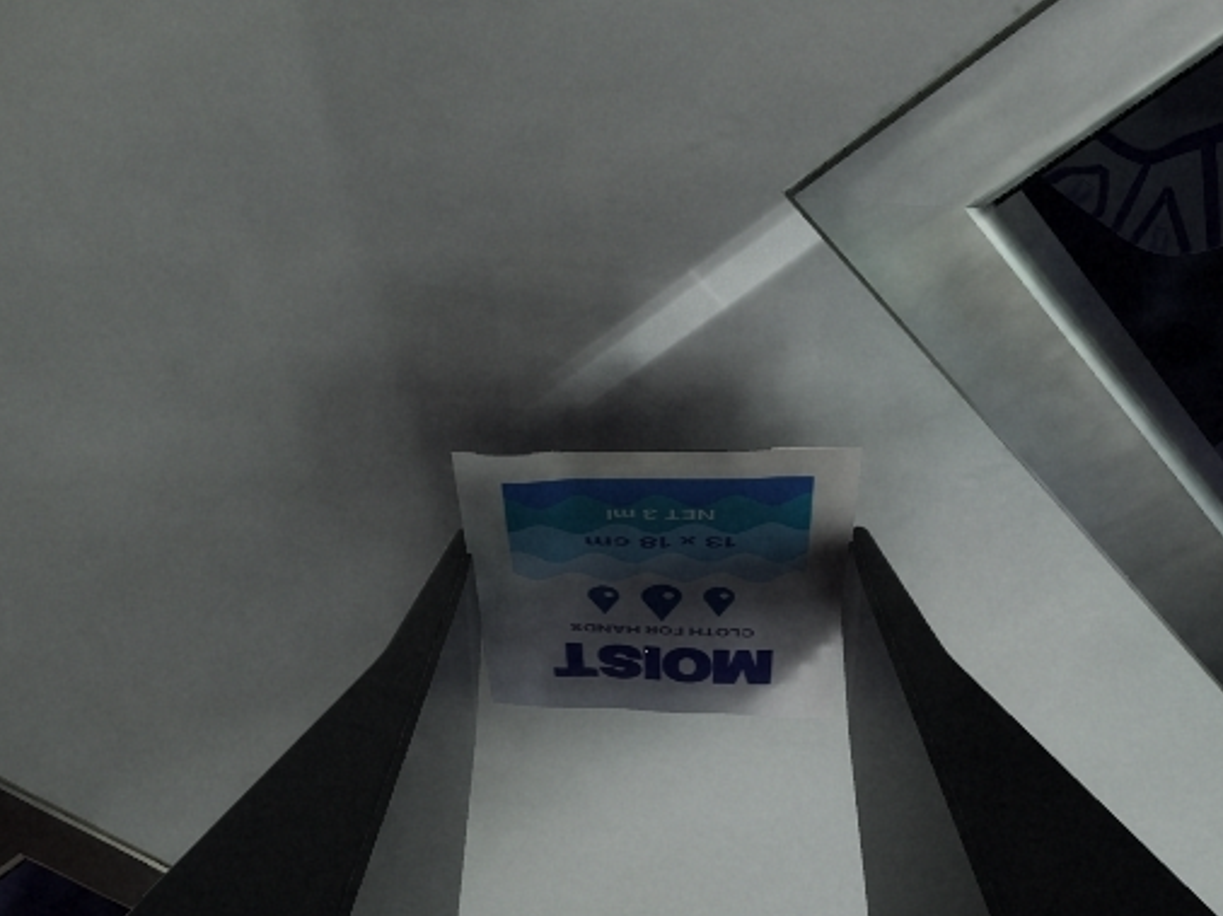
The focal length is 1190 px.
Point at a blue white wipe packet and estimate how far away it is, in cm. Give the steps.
Pixel: (699, 610)
Edge pixels: (476, 582), (843, 582)
Apparent span = 843 - 476 = 367 px
Actual span ≈ 5.0 cm
Depth = focal length * actual span / apparent span = 1190 * 5.0 / 367 = 16.2 cm
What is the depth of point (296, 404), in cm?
17.0
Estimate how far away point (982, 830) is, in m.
0.112
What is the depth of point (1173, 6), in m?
0.135
